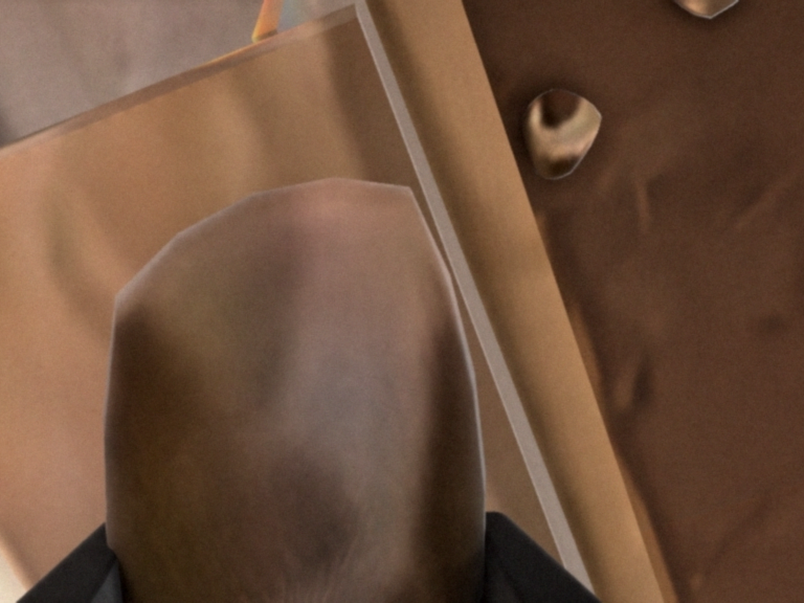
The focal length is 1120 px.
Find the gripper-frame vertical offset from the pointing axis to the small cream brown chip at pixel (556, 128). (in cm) down: 4.8 cm
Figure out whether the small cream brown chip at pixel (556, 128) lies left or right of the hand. right
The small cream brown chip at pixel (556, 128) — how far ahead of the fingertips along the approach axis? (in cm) roughly 27.2 cm
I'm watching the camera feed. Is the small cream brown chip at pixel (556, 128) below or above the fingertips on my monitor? above
